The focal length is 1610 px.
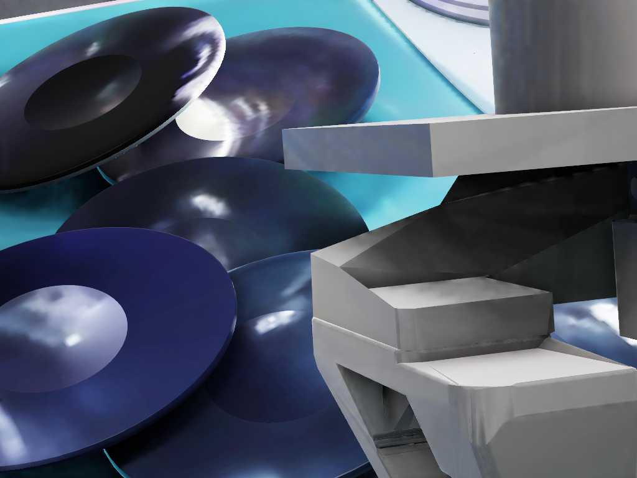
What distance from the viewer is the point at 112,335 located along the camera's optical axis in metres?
0.338

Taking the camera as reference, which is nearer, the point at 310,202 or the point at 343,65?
the point at 310,202

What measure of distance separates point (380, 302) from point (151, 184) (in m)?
0.193

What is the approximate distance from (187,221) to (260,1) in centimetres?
14.6

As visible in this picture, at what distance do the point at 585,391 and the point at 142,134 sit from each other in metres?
0.236

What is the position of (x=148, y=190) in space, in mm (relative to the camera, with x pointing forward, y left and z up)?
(385, 41, 12)

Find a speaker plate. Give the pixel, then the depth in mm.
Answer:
[130,70], 422 mm

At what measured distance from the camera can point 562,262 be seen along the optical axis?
0.738 feet

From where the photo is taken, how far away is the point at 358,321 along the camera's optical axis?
21.0cm

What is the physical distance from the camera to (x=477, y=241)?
22.8cm

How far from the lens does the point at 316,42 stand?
1.461 feet

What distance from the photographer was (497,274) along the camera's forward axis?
0.223 m

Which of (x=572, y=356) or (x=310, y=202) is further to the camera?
(x=310, y=202)

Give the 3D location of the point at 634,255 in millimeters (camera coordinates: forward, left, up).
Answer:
(193, -38, -2)

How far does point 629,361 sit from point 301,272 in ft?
0.249

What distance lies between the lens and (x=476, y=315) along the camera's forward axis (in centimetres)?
19.4

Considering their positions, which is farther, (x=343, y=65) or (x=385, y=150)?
(x=343, y=65)

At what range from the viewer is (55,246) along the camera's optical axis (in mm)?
363
